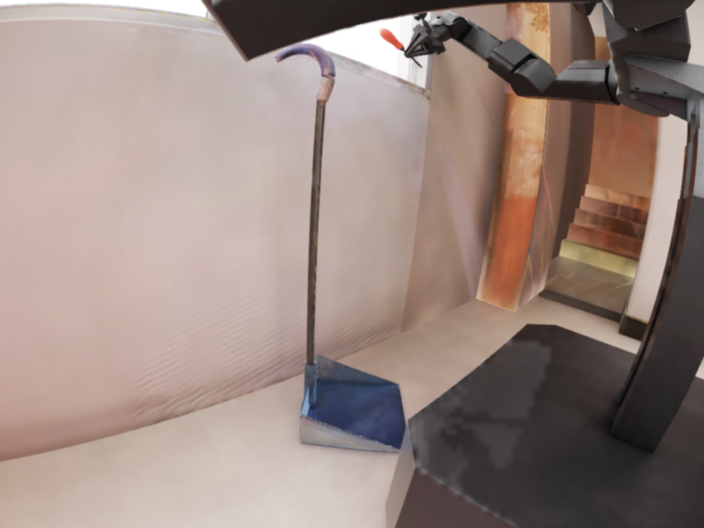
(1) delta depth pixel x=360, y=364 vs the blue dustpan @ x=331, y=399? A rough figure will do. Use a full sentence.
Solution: Relative to the camera, pixel x=360, y=364 is deeper than the blue dustpan @ x=331, y=399 by 18 cm.
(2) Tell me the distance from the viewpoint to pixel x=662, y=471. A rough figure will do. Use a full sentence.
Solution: From the viewpoint of this photo, pixel x=662, y=471 is 27 cm away.
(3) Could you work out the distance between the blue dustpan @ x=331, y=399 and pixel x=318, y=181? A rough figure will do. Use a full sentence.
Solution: The distance separating the blue dustpan @ x=331, y=399 and pixel x=318, y=181 is roughly 53 cm.
